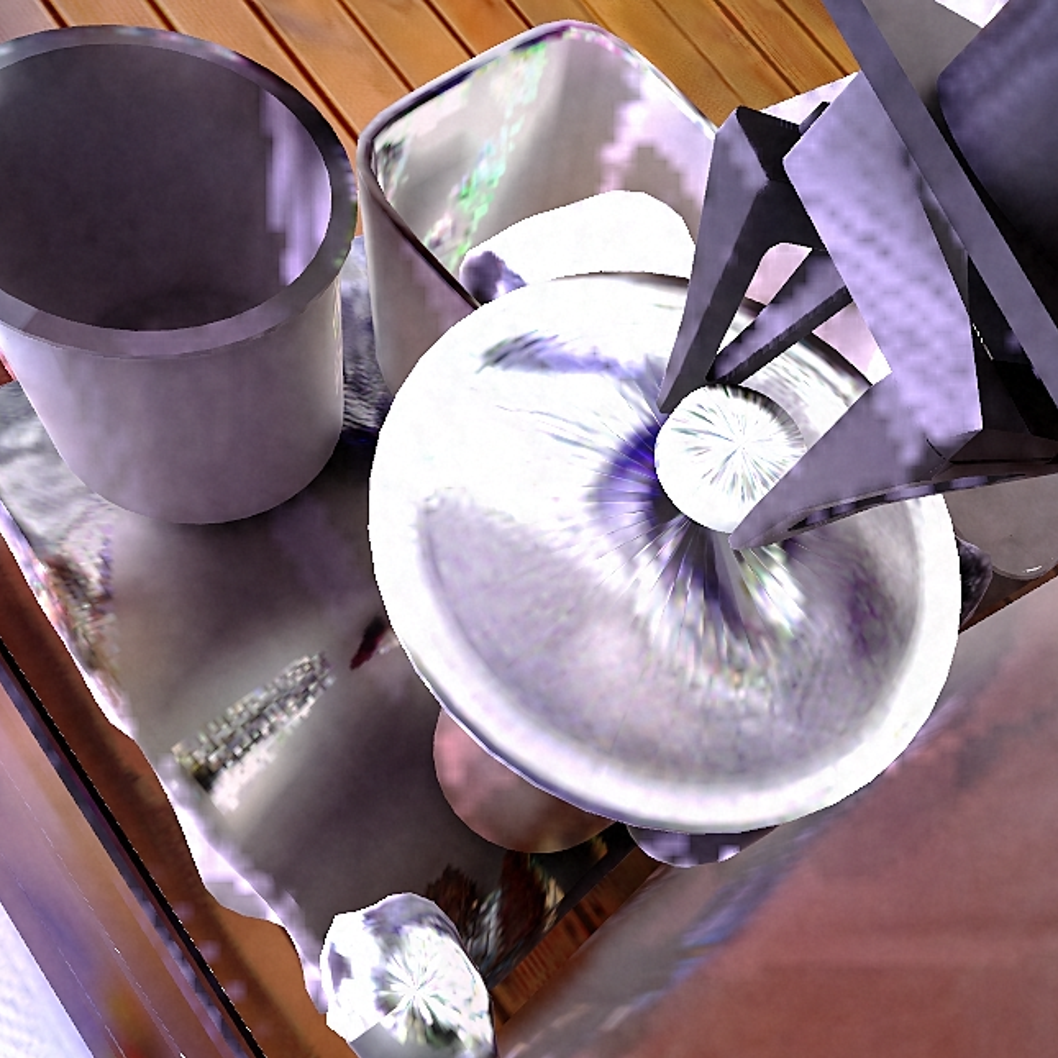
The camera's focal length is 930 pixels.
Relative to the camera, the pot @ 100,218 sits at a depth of 52 centimetres.
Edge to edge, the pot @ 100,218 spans 18 centimetres.
